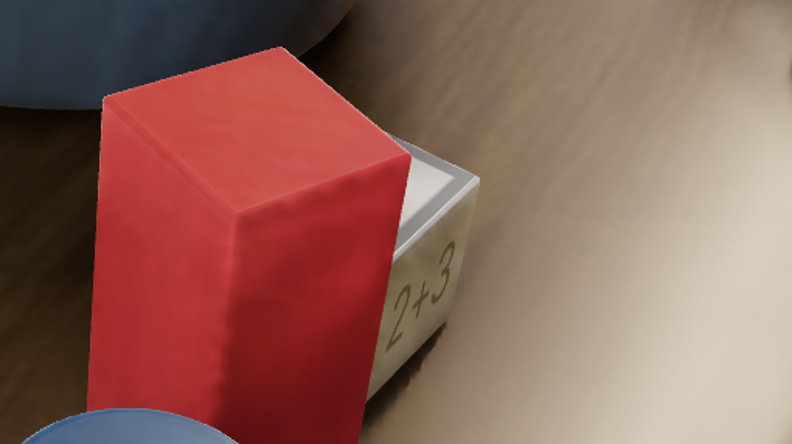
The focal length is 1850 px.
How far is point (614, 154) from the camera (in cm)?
35.9
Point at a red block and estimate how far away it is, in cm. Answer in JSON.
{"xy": [286, 225], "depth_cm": 23.5}
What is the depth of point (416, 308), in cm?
29.4
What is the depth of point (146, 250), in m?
0.246
